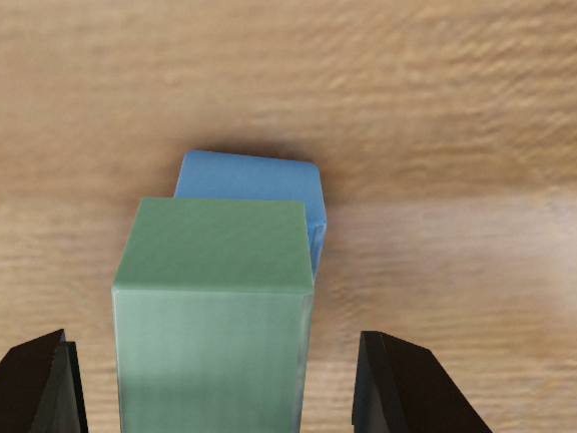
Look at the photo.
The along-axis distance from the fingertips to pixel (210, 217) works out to 0.009 meters.
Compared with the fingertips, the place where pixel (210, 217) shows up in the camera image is higher.
